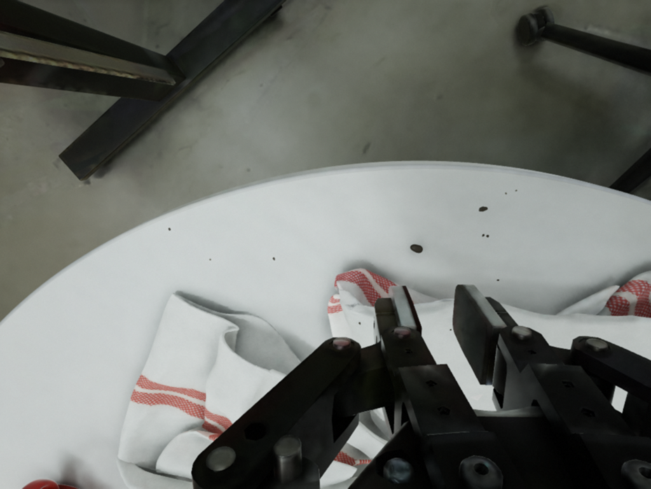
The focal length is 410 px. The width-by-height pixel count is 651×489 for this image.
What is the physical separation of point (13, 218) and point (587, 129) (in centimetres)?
143.0

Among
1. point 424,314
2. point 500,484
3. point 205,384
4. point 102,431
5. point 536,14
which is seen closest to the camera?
point 500,484

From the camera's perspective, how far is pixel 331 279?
0.917ft

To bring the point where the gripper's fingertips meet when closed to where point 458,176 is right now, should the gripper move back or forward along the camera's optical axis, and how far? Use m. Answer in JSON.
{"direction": "forward", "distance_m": 0.088}

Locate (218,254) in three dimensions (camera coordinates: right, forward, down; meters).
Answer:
(-0.073, 0.277, 0.007)

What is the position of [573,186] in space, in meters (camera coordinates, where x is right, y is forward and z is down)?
(0.155, 0.255, -0.036)

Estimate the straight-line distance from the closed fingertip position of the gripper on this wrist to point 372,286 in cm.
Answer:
9.8

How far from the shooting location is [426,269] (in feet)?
0.901

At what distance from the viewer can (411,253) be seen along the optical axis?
272 mm

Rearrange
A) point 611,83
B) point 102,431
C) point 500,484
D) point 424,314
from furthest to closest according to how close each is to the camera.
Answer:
1. point 611,83
2. point 102,431
3. point 424,314
4. point 500,484

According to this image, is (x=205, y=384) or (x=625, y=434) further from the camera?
(x=205, y=384)

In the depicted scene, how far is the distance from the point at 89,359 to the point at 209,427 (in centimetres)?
10.3

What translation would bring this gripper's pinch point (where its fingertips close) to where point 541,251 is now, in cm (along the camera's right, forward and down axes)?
(9.9, 10.0, -2.1)

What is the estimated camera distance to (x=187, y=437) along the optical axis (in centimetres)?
30.3

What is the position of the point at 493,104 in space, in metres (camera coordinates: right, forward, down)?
(0.383, 0.934, -0.319)

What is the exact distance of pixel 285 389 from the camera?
0.099 m

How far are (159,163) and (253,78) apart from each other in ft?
1.020

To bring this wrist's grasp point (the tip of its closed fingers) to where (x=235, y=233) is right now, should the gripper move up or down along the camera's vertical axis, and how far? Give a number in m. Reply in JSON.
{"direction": "up", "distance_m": 0.033}

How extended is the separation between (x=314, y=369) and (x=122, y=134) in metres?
0.962

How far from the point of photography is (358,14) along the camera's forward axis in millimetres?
892

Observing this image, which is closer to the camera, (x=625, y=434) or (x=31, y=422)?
(x=625, y=434)

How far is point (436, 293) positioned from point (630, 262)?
12.6 cm

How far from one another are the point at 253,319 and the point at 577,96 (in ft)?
3.174

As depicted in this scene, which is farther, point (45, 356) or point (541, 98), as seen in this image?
point (541, 98)

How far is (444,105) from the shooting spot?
93.9 cm

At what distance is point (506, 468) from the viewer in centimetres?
6.7

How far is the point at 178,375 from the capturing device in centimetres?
28.8
